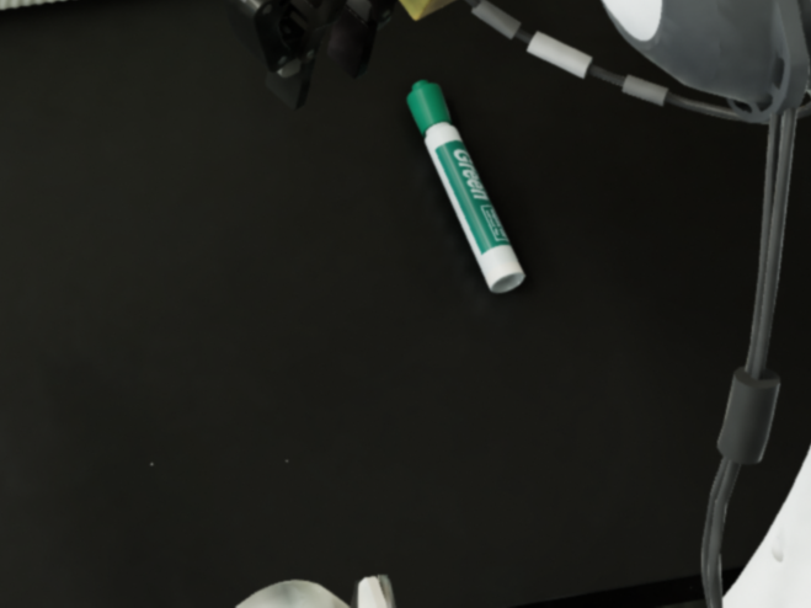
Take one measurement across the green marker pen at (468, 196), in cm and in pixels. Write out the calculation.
Actual span ~ 9.4 cm
Endpoints: (436, 123), (510, 289)
Span in pixels = sqrt((510 - 436)**2 + (289 - 123)**2) = 182 px
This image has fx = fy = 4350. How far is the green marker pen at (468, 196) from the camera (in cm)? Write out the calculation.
Depth = focal length * actual span / span in pixels = 4350 * 9.4 / 182 = 224.7 cm
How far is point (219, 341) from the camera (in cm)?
212.8
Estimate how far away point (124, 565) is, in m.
2.053
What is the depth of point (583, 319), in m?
2.162
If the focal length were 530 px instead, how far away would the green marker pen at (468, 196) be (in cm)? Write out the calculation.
Depth = focal length * actual span / span in pixels = 530 * 9.4 / 182 = 27.4 cm
